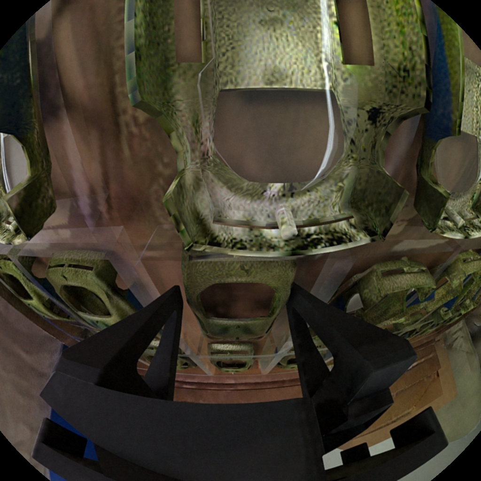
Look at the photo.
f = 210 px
how much further does the gripper need to advance to be level with pixel (277, 388)
(Unit: centimeters) Answer in JSON. -> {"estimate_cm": 4.6}
Along the approach axis only, how far from the fingertips to pixel (232, 380), in centimeters? Answer in JSON. -> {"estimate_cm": 5.8}
Which way must you shift to be aligned with pixel (277, 388): left or right? Answer in JSON. -> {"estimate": "right"}
Determine whether pixel (118, 278) is positioned to the right of the gripper in the frame. Answer in JSON. -> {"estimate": false}
